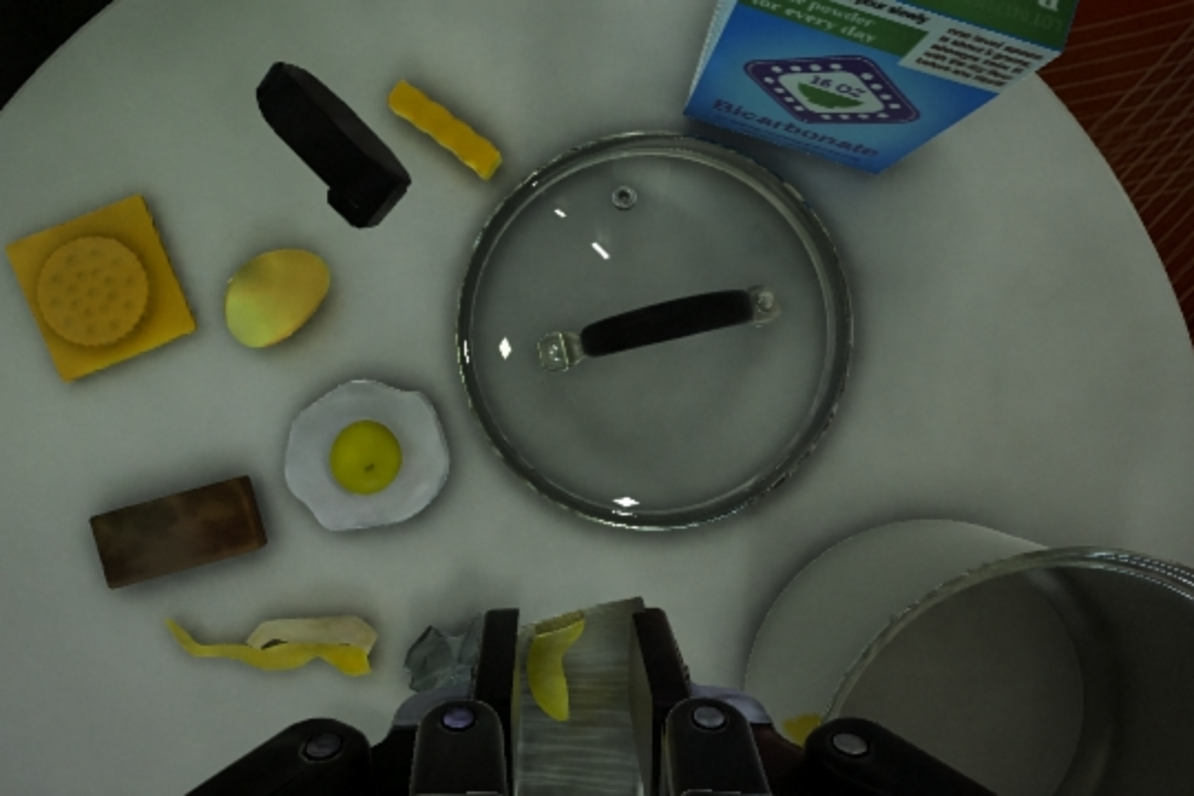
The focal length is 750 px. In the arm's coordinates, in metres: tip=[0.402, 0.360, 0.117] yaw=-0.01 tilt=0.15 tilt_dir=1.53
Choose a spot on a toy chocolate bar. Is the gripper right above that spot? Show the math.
Toy chocolate bar: at (200, 518)
Spot straight below the gripper: (558, 511)
Error right in the image ≈ -0.153 m
Error up in the image ≈ -0.002 m
Image right, in the arm's axes = (cos(yaw), sin(yaw)) = (cos(-0.01), sin(-0.01)) = (1.000, -0.010)
Image up, in the arm's axes = (-sin(yaw), cos(yaw)) = (0.010, 1.000)
Move = error right × image right + error up × image up = -0.153 × (1.000, -0.010) + (-0.002) × (0.010, 1.000) = (-0.153, 0.000) m
Goal = tip + move = (0.402, 0.360) + (-0.153, 0.000) = (0.249, 0.360) m
Distance to move = √((-0.153)² + 0.000²) = 0.153 m
Lined up (within 0.02 m)? 0.153 ≥ 0.02, so no
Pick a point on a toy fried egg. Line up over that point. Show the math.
Toy fried egg: at (385, 474)
Spot straight below the gripper: (558, 511)
Error right in the image ≈ -0.074 m
Error up in the image ≈ 0.017 m
Image right, in the arm's axes = (cos(yaw), sin(yaw)) = (cos(-0.01), sin(-0.01)) = (1.000, -0.010)
Image up, in the arm's axes = (-sin(yaw), cos(yaw)) = (0.010, 1.000)
Move = error right × image right + error up × image up = -0.074 × (1.000, -0.010) + 0.017 × (0.010, 1.000) = (-0.074, 0.018) m
Goal = tip + move = (0.402, 0.360) + (-0.074, 0.018) = (0.328, 0.378) m
Distance to move = √((-0.074)² + 0.018²) = 0.076 m
Already lined up (within 0.02 m)? 0.076 ≥ 0.02, so no
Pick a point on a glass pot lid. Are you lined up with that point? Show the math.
Glass pot lid: at (631, 401)
Spot straight below the gripper: (558, 511)
Error right in the image ≈ 0.029 m
Error up in the image ≈ 0.049 m
Image right, in the arm's axes = (cos(yaw), sin(yaw)) = (cos(-0.01), sin(-0.01)) = (1.000, -0.010)
Image up, in the arm's axes = (-sin(yaw), cos(yaw)) = (0.010, 1.000)
Move = error right × image right + error up × image up = 0.029 × (1.000, -0.010) + 0.049 × (0.010, 1.000) = (0.029, 0.049) m
Goal = tip + move = (0.402, 0.360) + (0.029, 0.049) = (0.431, 0.409) m
Distance to move = √(0.029² + 0.049²) = 0.057 m
Lined up (within 0.02 m)? 0.057 ≥ 0.02, so no
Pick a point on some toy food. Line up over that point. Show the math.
Toy food: at (279, 281)
Spot straight below the gripper: (558, 511)
Error right in the image ≈ -0.119 m
Error up in the image ≈ 0.099 m
Image right, in the arm's axes = (cos(yaw), sin(yaw)) = (cos(-0.01), sin(-0.01)) = (1.000, -0.010)
Image up, in the arm's axes = (-sin(yaw), cos(yaw)) = (0.010, 1.000)
Move = error right × image right + error up × image up = -0.119 × (1.000, -0.010) + 0.099 × (0.010, 1.000) = (-0.118, 0.100) m
Goal = tip + move = (0.402, 0.360) + (-0.118, 0.100) = (0.284, 0.460) m
Distance to move = √((-0.118)² + 0.100²) = 0.155 m
Already lined up (within 0.02 m)? 0.155 ≥ 0.02, so no
